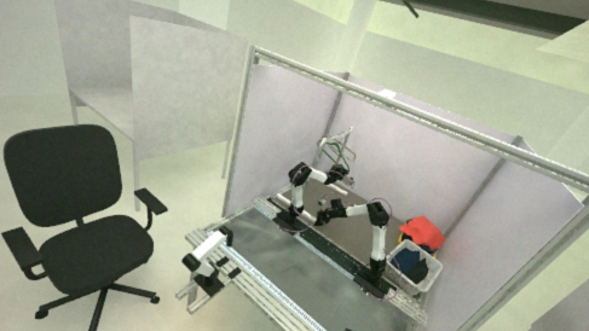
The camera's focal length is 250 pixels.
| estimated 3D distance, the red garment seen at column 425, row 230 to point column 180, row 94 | 2.2 meters |
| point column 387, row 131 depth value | 1.9 meters |
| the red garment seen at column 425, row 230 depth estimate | 1.7 meters |
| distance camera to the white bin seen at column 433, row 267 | 1.6 meters |
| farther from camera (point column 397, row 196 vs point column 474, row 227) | Point column 397, row 196 |
